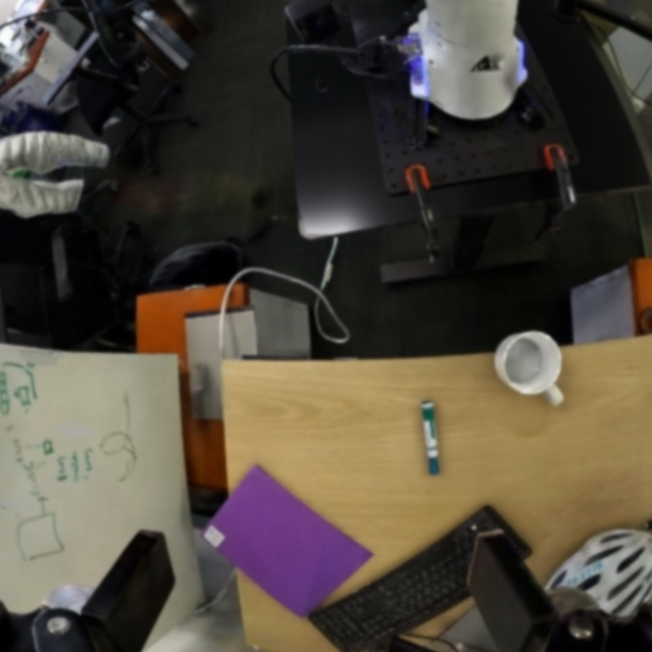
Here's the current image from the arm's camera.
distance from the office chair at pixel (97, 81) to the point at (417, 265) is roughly 1.61 metres
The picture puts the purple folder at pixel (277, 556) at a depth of 0.69 metres.
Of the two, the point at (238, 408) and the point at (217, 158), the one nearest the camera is the point at (238, 408).
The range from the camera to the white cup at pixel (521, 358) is 0.57 metres.
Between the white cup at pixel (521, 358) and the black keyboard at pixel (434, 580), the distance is 0.43 metres.
